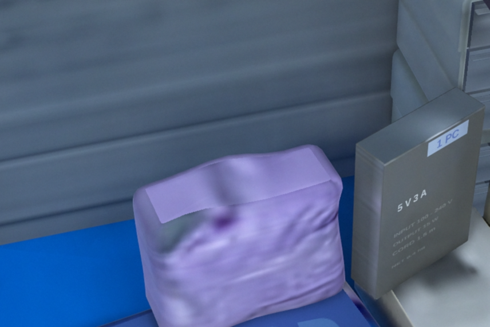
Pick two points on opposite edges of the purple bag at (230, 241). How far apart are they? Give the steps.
True size ≈ 19.4 cm
Endpoints: (140, 255), (338, 225)
Apparent size = √((338 - 140)² + (255 - 225)²) = 200 px
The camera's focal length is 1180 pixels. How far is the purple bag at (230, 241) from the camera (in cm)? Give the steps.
Depth = focal length × true size / apparent size = 1180 × 19.4 / 200 = 114.5 cm
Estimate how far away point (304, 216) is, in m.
1.11
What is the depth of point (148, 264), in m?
1.13
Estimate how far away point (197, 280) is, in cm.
111.5
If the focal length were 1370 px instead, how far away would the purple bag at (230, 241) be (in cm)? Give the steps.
Depth = focal length × true size / apparent size = 1370 × 19.4 / 200 = 132.9 cm
